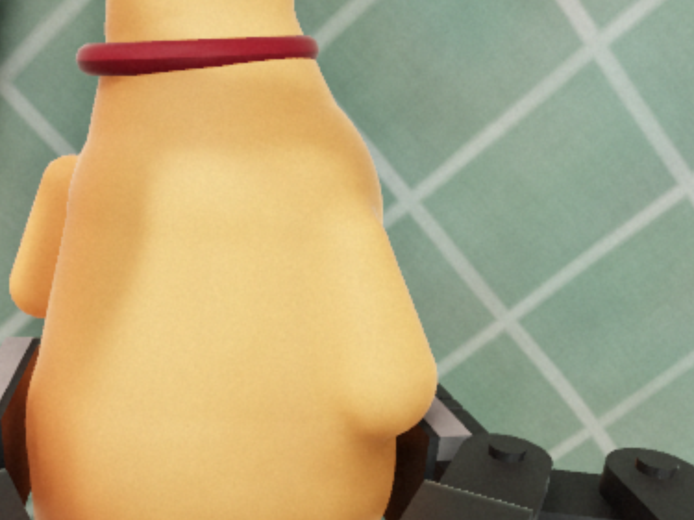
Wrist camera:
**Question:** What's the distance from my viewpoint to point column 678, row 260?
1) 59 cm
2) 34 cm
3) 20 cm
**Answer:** 3)

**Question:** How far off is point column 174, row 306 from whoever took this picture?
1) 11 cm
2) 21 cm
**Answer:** 1)

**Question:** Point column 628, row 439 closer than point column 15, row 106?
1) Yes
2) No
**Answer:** 2)

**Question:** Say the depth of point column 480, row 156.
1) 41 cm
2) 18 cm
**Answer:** 2)

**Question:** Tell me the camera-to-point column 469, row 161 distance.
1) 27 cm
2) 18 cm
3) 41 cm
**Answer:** 2)

